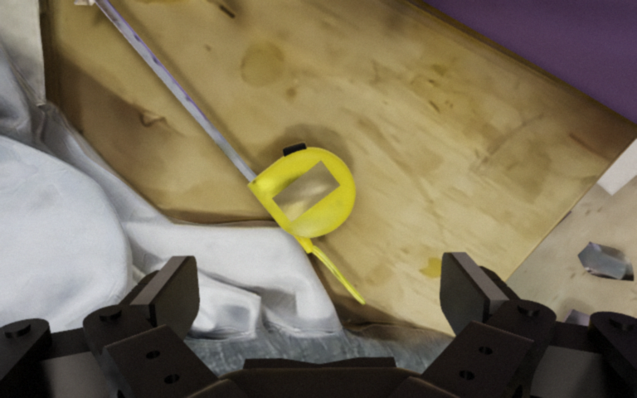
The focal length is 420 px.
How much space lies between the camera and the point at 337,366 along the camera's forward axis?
3.33 inches

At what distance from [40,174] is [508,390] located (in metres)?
0.228

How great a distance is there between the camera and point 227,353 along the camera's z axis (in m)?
0.262

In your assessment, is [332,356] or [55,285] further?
[332,356]

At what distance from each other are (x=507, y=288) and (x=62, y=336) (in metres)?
0.120

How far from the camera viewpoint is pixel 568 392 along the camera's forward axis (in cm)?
9.7

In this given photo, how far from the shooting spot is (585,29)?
7.77 inches

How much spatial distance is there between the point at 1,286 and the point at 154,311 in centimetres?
9.6

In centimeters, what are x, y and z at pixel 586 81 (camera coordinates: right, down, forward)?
(16.7, -7.3, 26.0)

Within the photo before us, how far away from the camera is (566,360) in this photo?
9.5cm

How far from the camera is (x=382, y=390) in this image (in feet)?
0.250

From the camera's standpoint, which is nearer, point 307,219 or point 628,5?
point 628,5

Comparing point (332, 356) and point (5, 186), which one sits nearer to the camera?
point (5, 186)

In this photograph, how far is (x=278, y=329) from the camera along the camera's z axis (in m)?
0.297

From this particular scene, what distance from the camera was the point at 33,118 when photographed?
23.9cm

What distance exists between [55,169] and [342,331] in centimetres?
20.9

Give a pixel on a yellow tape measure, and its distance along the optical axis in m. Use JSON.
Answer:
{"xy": [309, 192], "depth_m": 0.268}

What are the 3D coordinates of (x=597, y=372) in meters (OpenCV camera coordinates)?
(0.062, 0.039, 0.094)
